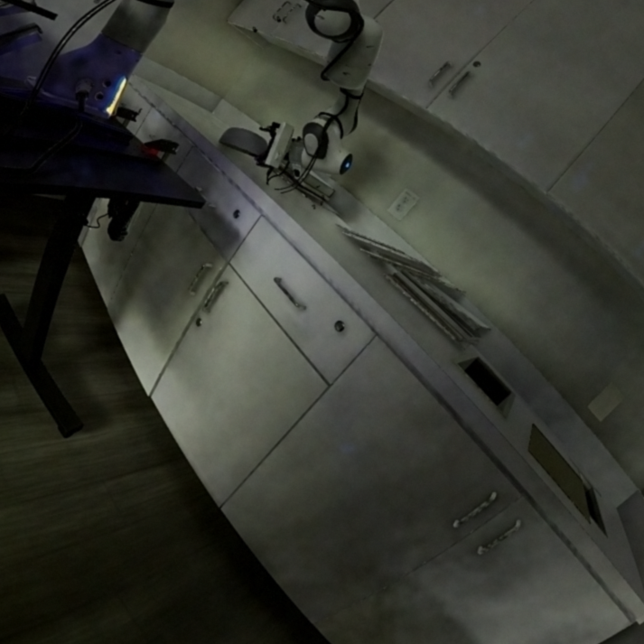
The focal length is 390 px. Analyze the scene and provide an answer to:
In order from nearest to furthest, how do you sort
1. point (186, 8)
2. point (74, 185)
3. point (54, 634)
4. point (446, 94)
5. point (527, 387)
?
point (74, 185), point (54, 634), point (446, 94), point (527, 387), point (186, 8)

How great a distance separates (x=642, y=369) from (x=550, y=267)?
1.521 ft

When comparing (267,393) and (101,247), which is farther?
(101,247)

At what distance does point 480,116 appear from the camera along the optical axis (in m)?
0.944

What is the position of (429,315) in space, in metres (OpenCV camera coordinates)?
(0.291, -0.019, 1.027)

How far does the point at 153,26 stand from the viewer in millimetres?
556

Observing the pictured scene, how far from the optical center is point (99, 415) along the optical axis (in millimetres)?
1116

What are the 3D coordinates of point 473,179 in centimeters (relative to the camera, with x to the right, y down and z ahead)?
(53.3, -52.3, 126.1)

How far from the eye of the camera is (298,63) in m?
1.703

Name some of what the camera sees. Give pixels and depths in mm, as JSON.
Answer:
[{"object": "white bowl", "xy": [235, 135], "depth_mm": 1109}]

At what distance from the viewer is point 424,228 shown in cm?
135.6

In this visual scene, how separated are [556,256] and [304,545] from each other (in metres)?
1.165

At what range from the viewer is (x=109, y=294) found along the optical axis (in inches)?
54.56

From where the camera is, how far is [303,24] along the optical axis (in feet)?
4.233

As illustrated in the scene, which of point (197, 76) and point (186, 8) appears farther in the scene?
point (197, 76)

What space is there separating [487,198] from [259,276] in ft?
2.766

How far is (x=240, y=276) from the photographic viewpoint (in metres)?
1.014

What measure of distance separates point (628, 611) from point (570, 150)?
113.4cm
